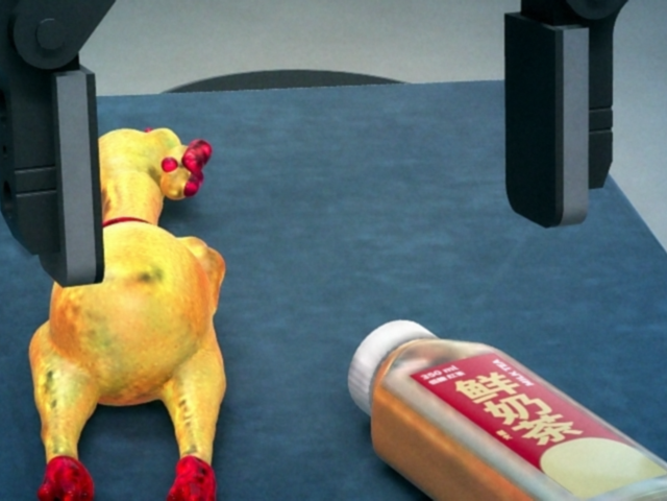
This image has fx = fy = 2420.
<question>Is distance camera to the surface at x=220, y=225 smaller than 70 centimetres?</question>
<answer>No</answer>
<question>Which lies at the greater depth: the surface at x=497, y=130 or the yellow rubber chicken located at x=133, y=335?</question>
<answer>The surface at x=497, y=130</answer>
<question>The surface at x=632, y=364 and the surface at x=305, y=184: which one is nearer to the camera?</question>
<answer>The surface at x=632, y=364</answer>
<question>Distance of the surface at x=511, y=211 from the lens? Answer in cm. Roughly is fine. Don't use digits.</question>
<answer>One hundred seventeen centimetres</answer>
